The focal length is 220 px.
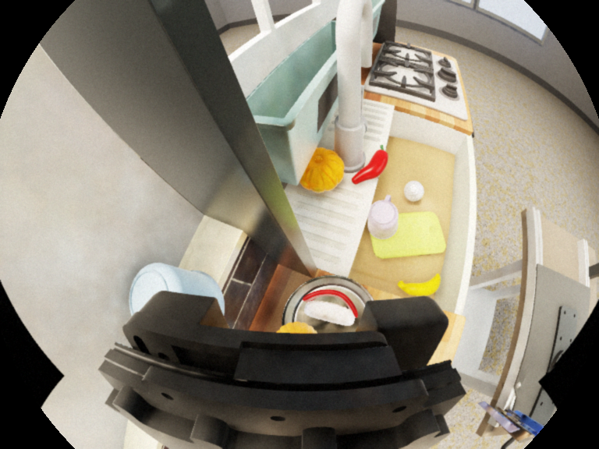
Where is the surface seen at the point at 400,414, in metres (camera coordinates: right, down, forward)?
(0.018, 0.034, 0.025)

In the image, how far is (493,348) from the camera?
518mm

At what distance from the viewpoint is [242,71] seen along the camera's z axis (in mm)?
137

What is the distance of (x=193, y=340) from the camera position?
3.5 cm

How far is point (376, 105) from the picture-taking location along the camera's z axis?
1.111 feet

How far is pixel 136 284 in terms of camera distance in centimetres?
9.9

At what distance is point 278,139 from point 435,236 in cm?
29.5

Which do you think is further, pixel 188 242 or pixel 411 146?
pixel 411 146

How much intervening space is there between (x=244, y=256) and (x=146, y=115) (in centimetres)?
13.4

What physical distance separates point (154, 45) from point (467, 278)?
0.330m

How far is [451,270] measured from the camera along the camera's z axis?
0.260 m

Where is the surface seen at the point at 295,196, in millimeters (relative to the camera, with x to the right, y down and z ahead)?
(-5, -38, 290)

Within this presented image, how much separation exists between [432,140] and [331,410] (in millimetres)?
470

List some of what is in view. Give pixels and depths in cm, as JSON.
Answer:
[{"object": "tap spout", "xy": [349, 15], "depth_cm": 11.5}, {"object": "yellow toy", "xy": [410, 288], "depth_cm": 28.6}, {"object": "green cutting board", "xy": [415, 235], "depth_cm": 32.0}, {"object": "purple cup", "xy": [377, 224], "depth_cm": 30.1}]

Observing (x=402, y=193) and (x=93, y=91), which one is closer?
(x=93, y=91)

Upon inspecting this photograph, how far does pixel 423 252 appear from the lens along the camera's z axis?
1.008 feet

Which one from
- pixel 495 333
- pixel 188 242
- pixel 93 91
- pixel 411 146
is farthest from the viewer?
pixel 495 333

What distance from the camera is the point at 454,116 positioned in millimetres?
305
